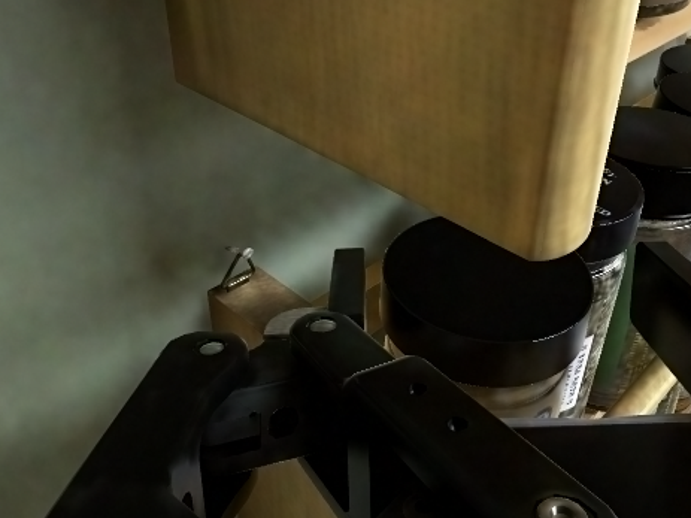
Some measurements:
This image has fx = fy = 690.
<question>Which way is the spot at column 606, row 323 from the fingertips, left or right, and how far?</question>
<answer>1.6 inches to the right, more or less.</answer>
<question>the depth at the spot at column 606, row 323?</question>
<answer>Close to 8.2 inches.</answer>
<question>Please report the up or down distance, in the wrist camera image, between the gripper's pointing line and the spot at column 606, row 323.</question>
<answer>Go 1.1 inches down.</answer>
